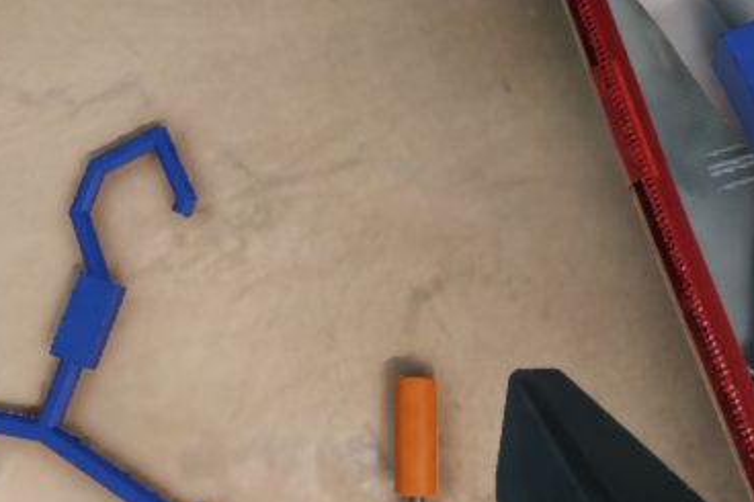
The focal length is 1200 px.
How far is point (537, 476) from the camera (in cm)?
8.7
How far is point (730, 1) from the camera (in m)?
0.410
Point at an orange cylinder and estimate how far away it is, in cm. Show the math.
Position in the image: (419, 431)
Opposite edges: (393, 472), (438, 472)
Span in pixels = 438 - 393 = 45 px
Real span ≈ 1.5 cm
Distance = focal length * real span / span in pixels = 1200 * 1.5 / 45 = 40.0 cm
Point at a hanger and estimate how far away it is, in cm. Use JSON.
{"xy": [78, 335], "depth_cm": 43.5}
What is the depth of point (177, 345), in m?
0.437
